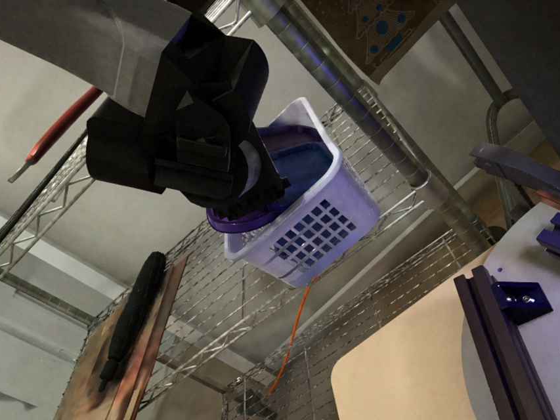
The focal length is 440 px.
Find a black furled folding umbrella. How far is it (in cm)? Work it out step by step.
Pixel: (156, 269)
Edge pixels: (98, 391), (161, 253)
Size in pixels = sqrt((161 - 98)^2 + (391 - 253)^2) = 152 px
Physical size ≈ 30.0 cm
Distance from the camera = focal length * physical size / size in pixels = 440 * 30.0 / 152 = 86.8 cm
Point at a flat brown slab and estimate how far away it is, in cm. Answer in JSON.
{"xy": [132, 374], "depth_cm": 76.9}
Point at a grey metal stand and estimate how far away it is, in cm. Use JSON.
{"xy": [495, 94], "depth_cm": 112.7}
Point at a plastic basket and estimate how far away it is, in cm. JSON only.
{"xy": [342, 176], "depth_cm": 51.2}
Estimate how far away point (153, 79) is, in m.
0.265
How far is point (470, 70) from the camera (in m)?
1.250
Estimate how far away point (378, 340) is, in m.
0.406
